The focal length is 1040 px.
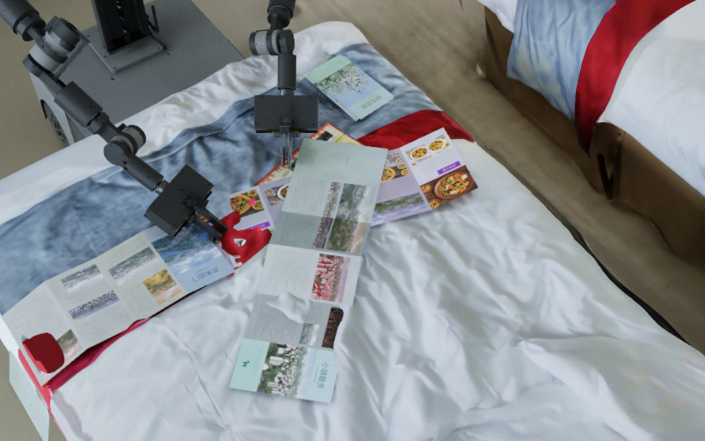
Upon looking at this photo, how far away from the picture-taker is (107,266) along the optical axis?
2.437 m

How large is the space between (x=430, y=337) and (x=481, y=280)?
0.671 feet

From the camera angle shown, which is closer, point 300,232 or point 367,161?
point 300,232

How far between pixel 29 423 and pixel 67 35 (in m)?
1.046

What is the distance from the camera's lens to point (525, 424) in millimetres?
2154

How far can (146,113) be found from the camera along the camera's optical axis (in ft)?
8.997

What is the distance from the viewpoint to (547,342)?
2287 millimetres

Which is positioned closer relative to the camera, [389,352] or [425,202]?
[389,352]

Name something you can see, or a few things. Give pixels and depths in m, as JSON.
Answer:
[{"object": "purple food brochure", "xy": [431, 183], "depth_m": 2.575}, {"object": "open brochure", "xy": [152, 268], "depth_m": 2.423}, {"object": "cream brochure", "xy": [330, 128], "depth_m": 2.707}, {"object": "pale green brochure", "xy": [335, 214], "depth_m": 2.520}]

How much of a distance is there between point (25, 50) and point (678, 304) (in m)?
2.340

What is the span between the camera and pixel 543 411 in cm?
216.8

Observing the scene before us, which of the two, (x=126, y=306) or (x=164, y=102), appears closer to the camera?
(x=126, y=306)

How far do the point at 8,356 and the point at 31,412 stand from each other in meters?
0.475

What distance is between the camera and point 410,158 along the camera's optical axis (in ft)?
8.647

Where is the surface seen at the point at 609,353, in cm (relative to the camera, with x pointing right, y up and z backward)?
(55.6, -28.7, -223.7)

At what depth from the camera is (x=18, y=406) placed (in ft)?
9.235

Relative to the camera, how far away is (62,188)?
2.577 metres

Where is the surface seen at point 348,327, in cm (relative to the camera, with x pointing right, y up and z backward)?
(-0.9, -23.8, -231.4)
